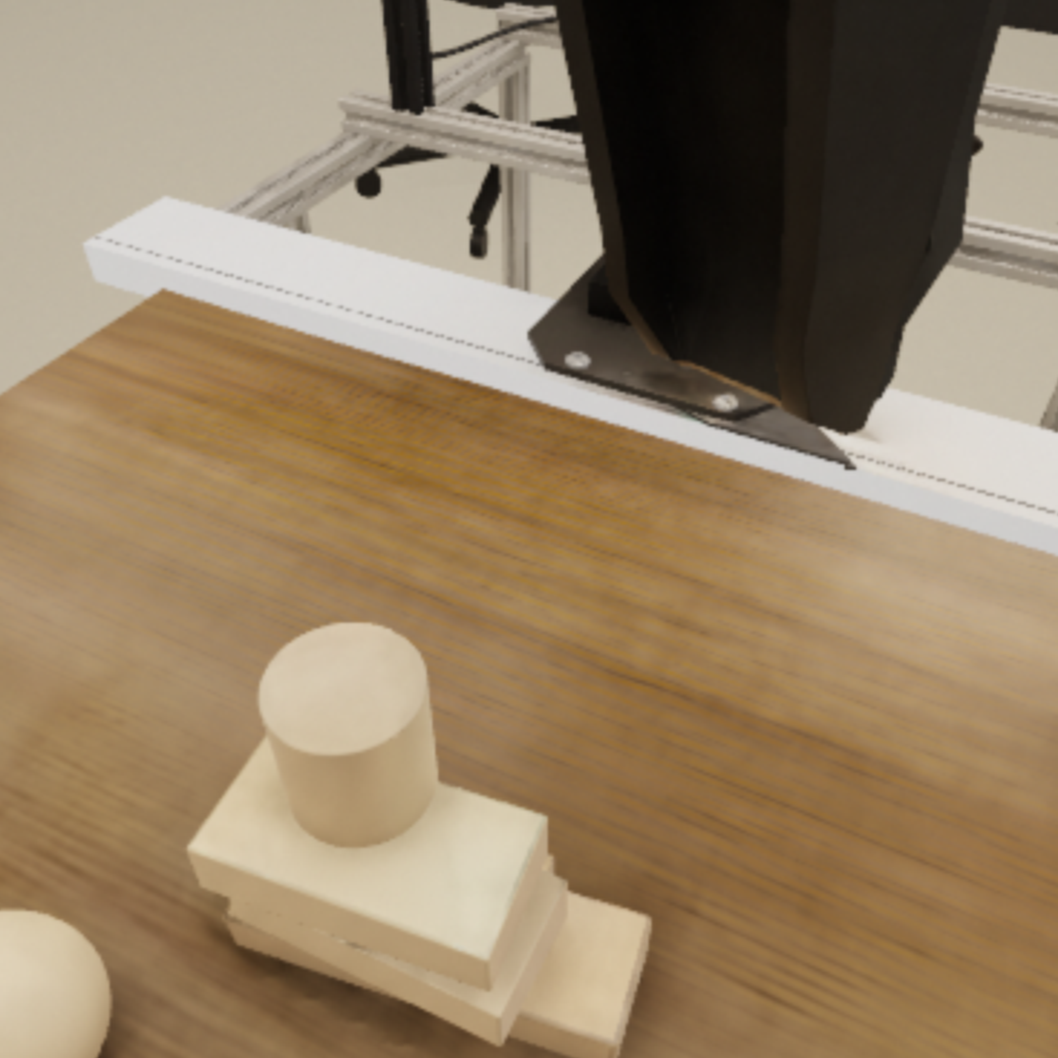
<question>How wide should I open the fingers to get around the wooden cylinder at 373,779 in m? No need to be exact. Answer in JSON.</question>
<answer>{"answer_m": 0.03}</answer>
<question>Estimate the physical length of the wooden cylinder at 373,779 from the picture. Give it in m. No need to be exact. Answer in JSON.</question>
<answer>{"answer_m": 0.04}</answer>
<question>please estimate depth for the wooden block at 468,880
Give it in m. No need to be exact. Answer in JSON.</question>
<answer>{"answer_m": 0.18}</answer>
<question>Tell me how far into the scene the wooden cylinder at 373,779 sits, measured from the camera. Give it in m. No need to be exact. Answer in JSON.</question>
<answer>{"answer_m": 0.17}</answer>
